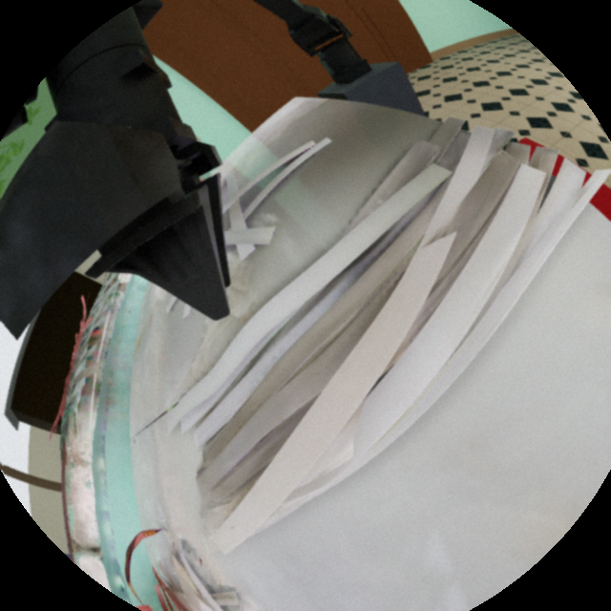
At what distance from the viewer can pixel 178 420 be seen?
0.192m

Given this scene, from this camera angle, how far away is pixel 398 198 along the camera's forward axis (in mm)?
128

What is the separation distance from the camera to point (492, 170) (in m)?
0.093

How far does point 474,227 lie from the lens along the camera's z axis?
9.4cm

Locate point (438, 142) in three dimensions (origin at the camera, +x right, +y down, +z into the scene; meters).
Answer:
(0.099, -0.121, 0.129)

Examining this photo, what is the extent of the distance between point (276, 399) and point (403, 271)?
9.3 cm

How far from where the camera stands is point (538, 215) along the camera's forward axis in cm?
7.4

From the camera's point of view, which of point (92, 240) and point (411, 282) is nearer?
point (92, 240)

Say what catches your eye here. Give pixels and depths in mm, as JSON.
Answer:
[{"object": "white strip", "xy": [388, 208], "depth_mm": 130}, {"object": "cream-white strip", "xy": [263, 500], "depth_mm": 96}, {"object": "greyish-taupe strip", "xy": [289, 402], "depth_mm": 114}]

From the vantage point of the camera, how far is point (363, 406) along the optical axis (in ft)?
0.320

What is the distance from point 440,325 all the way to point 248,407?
0.119 metres

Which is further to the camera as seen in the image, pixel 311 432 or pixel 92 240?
pixel 311 432

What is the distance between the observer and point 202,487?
0.141 metres

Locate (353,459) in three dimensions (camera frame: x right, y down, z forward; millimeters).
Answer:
(22, 70, 91)

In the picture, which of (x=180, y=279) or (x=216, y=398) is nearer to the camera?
(x=180, y=279)

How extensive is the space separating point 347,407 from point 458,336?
55 millimetres

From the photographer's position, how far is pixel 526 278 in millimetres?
70

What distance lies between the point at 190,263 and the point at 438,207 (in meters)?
0.130
